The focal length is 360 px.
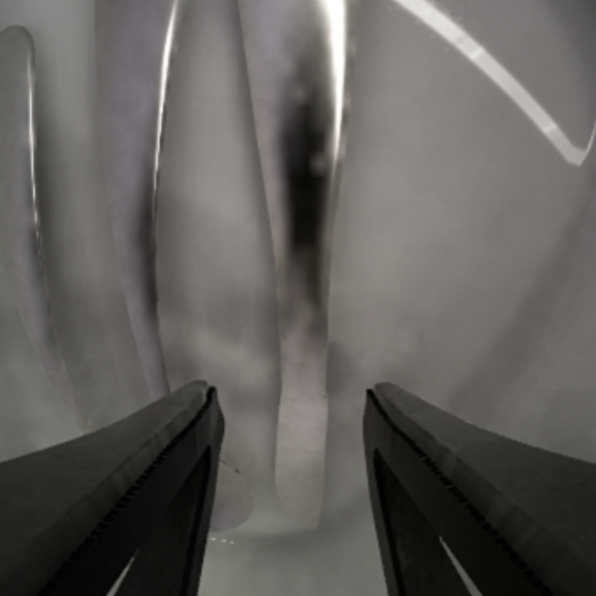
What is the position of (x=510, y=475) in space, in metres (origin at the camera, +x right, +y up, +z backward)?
(0.020, -0.018, -0.028)

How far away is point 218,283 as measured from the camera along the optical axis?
70mm

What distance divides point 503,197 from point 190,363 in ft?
0.249

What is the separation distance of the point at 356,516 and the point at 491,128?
0.135 metres

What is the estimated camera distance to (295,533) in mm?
140

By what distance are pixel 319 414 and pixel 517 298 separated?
0.177 ft

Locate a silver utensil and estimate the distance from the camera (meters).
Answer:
(132, 20), 0.039 meters

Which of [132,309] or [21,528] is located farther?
[132,309]

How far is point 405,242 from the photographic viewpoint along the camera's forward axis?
6.5 cm

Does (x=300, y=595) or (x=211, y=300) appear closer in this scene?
(x=211, y=300)

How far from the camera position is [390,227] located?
0.063m

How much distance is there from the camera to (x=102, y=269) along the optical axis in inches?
2.66

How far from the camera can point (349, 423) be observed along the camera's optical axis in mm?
94

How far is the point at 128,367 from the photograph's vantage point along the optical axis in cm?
8.3

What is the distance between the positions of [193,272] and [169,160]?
0.022 meters

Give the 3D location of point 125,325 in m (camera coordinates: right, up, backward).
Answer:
(-0.039, -0.007, -0.076)

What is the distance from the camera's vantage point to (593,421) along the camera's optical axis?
0.179 feet

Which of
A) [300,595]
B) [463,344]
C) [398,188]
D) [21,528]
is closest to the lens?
[21,528]
